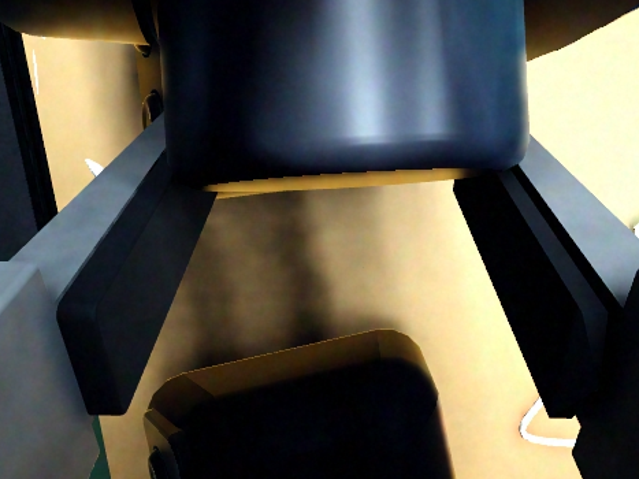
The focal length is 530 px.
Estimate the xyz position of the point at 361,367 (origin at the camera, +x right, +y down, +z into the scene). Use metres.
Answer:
(0.016, 0.047, 0.196)

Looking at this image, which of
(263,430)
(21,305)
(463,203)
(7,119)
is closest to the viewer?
(21,305)

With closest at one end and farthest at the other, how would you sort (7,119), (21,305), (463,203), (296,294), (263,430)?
(21,305) < (463,203) < (263,430) < (296,294) < (7,119)

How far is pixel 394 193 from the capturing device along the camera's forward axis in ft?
0.811

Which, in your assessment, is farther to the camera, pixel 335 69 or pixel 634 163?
pixel 634 163

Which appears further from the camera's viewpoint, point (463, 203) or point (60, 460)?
point (463, 203)

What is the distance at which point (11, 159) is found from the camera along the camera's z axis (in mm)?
599

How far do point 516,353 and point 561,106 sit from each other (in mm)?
122

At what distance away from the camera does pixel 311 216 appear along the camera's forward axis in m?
0.244

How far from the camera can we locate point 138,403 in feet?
0.791

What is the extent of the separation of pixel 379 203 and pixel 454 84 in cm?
20.2

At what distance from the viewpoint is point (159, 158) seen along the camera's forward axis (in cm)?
6.5

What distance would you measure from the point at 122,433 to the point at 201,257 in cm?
8.5

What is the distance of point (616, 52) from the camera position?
0.254m

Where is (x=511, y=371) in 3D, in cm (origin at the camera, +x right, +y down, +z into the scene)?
(9.3, 6.4, 25.7)

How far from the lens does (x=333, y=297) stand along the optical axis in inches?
9.73

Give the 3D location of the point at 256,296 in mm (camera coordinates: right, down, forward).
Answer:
(-28, 26, 244)

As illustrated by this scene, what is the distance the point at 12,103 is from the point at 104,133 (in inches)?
18.19

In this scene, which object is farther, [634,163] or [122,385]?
[634,163]

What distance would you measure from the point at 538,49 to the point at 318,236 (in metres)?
0.177

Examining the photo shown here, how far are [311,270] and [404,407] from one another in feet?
0.265

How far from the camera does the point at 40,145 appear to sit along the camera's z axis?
0.704 m

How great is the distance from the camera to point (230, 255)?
24.1 centimetres
